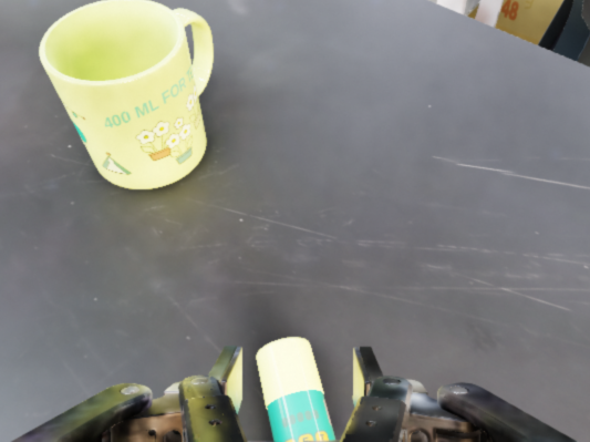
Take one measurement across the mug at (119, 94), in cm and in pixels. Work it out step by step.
Actual size ≈ 8.7 cm
Opposite edges: (58, 94), (200, 94)
Apparent size = 200 − 58 = 142 px
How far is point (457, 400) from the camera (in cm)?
14.1
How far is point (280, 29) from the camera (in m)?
0.480
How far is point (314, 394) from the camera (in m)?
0.259
